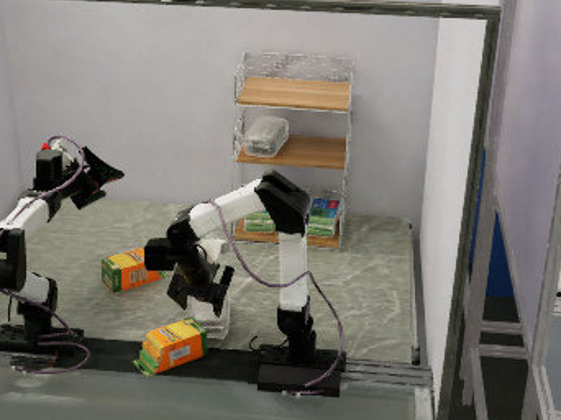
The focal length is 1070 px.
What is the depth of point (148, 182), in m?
3.133
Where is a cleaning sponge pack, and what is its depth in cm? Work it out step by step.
Location: (156, 356)
Opposite edges: (139, 357), (206, 332)
Span in the image = sqrt((206 - 139)^2 + (357 - 332)^2) = 72 px
Physical span ≈ 16.2 cm
Distance = focal length * physical span / span in the image = 1070 * 16.2 / 72 = 240.8 cm
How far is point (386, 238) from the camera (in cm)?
296.9
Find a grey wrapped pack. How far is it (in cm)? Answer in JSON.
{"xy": [256, 140], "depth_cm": 282.4}
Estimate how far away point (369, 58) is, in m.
2.894
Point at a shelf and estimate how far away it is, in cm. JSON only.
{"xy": [294, 91], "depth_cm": 284.1}
